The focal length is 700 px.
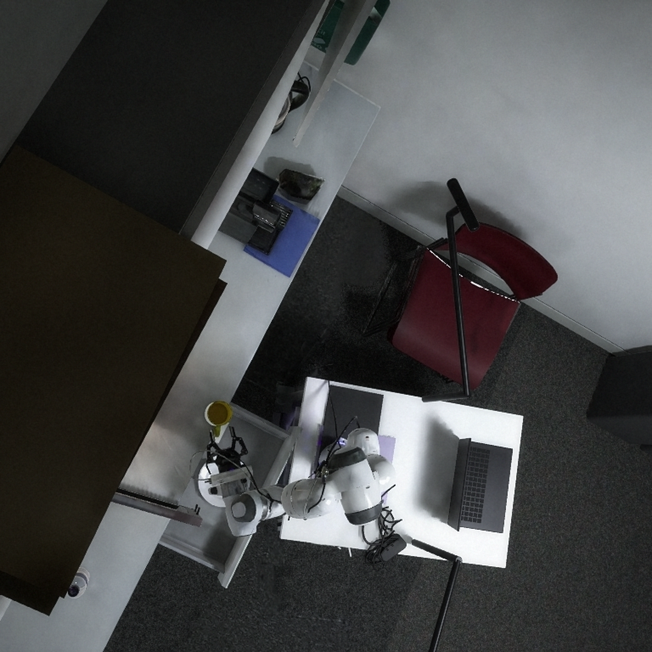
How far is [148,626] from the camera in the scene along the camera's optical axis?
121.26 inches

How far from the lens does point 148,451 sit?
2.327 m

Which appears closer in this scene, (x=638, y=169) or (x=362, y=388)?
(x=638, y=169)

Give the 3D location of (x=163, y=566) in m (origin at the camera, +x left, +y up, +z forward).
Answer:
(0.723, -1.070, 3.131)

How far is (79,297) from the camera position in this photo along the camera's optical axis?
100.2cm

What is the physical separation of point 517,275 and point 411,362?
78.8 cm

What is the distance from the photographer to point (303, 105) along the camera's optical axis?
104.13 inches

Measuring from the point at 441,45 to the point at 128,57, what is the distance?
1435 mm

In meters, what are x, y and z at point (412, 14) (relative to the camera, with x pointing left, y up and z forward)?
(-0.268, 0.967, 2.189)

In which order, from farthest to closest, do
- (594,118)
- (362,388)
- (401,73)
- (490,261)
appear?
1. (490,261)
2. (362,388)
3. (401,73)
4. (594,118)

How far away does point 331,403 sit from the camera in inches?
101.23

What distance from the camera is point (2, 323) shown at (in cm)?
97.1

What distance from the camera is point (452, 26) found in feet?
7.078

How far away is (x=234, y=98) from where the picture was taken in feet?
3.675

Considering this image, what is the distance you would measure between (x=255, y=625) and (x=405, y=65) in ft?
8.049

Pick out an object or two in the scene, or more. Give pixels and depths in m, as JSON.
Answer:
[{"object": "wall cupboard door", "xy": [356, 16], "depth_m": 1.358}, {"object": "black container", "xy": [308, 186], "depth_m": 2.558}, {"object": "blue cloth", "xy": [278, 257], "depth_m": 2.528}]

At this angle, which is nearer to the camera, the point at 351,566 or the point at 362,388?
the point at 362,388

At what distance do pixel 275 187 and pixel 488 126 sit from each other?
822 millimetres
